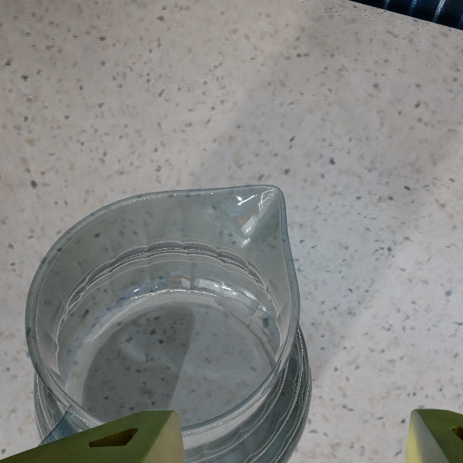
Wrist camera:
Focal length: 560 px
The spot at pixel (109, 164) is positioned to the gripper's left.
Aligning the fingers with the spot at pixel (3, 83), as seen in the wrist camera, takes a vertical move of 12mm up.
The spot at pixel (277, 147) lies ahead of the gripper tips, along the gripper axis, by 235mm.
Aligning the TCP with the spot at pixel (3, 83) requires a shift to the left.
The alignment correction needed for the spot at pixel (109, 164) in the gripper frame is 93mm to the left and 23mm down.
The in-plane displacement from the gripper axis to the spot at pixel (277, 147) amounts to 5mm to the left and 21mm down.
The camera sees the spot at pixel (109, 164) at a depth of 291mm.
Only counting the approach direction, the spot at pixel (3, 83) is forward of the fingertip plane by 249mm.
